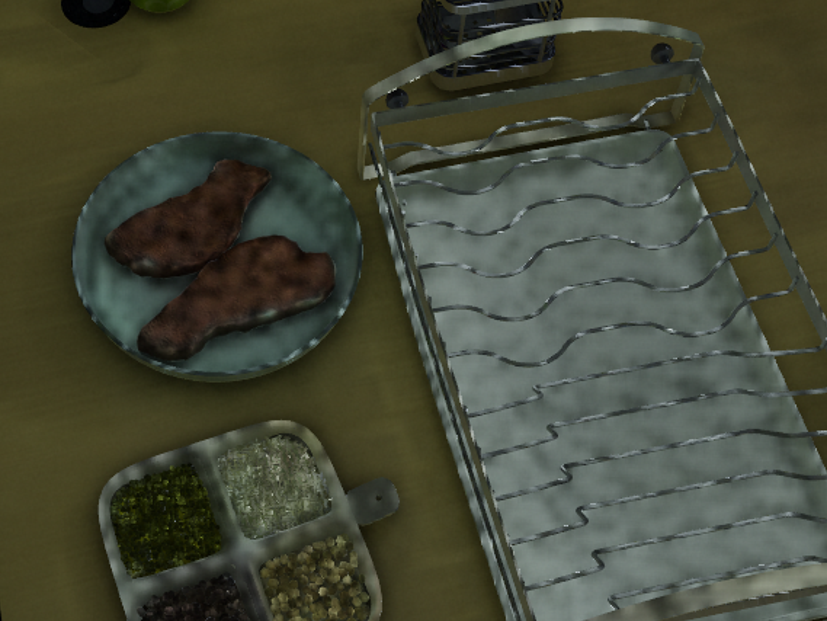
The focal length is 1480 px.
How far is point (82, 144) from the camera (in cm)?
115.6
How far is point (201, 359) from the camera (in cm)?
103.6
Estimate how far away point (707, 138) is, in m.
1.144
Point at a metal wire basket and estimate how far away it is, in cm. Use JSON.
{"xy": [432, 39], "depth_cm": 119.7}
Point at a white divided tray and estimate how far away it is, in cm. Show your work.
Position in the image: (268, 544)
Opposite edges: (120, 598), (399, 505)
Apparent span = √((399 - 120)² + (598 - 505)²) = 294 px
Actual span ≈ 18.6 cm
Distance = focal length · actual span / apparent span = 1480 · 18.6 / 294 = 93.6 cm
